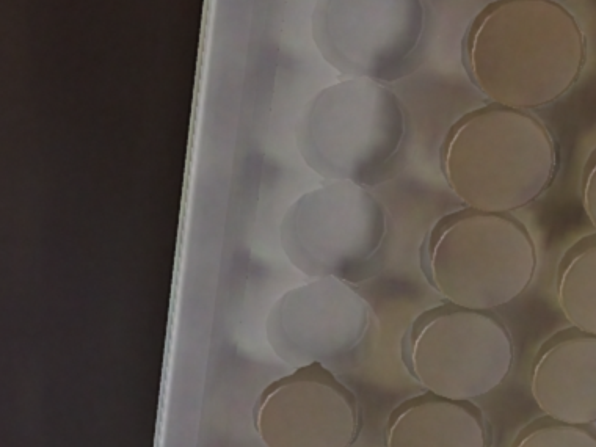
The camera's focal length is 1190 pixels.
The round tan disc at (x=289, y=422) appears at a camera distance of 13.5 cm.
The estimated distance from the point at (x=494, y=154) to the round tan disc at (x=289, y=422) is 3.9 cm.
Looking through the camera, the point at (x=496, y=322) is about 12.9 cm away.
